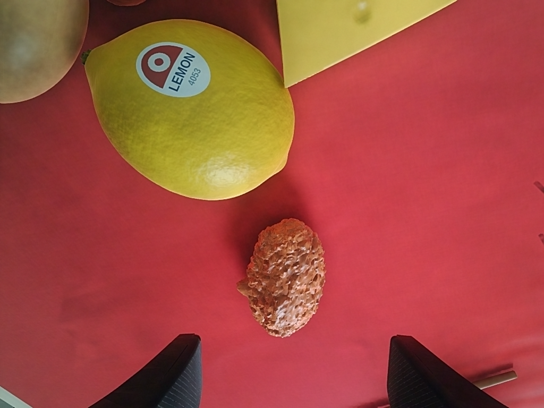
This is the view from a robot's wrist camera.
Operator: how far is it point column 127, row 357 to point column 532, row 133
[mm] Leave out the unit.
Robot: 256
Operator: how much farther is the brown chopstick located at column 482, row 385 compared to point column 129, row 292
[mm] Leave out the unit.
Robot: 37
Operator: What's the z-distance of the yellow lemon located at column 172, row 71 from the camera? [mm] Leave out the unit.
Robot: 102
Operator: How far from the camera would you say point column 532, row 133 is? [mm] Leave out the unit.
Robot: 158
Operator: Is point column 139, row 72 nearer to the point the photo was taken from than point column 292, row 239? Return a boolean.
Robot: True
Operator: If I'm looking through this camera, how far away is point column 84, row 103? [mm] Leave out the unit.
Robot: 155
Operator: Tell me the distance from the viewpoint to point column 298, row 251. [mm] Leave out the unit.
Robot: 166
Operator: Guess how far point column 127, row 357 is from the lens. [mm] Leave out the unit.
Robot: 254
